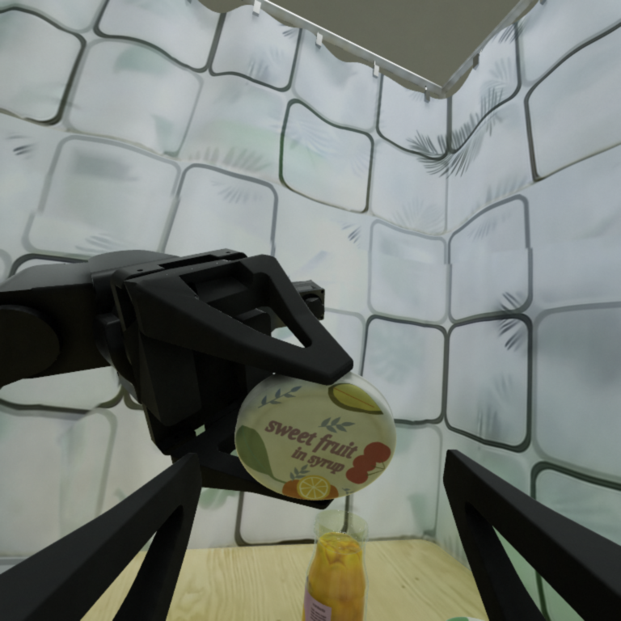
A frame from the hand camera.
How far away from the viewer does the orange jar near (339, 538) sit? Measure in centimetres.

Approximately 29.2 cm

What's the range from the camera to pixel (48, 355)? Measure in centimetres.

Approximately 18.4 cm

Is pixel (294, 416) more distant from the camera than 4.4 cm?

Yep

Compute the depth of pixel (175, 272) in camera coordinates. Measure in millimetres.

Approximately 127 mm

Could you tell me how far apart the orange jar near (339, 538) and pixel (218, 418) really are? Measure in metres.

Approximately 0.211 m

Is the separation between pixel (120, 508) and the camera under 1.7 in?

Nope

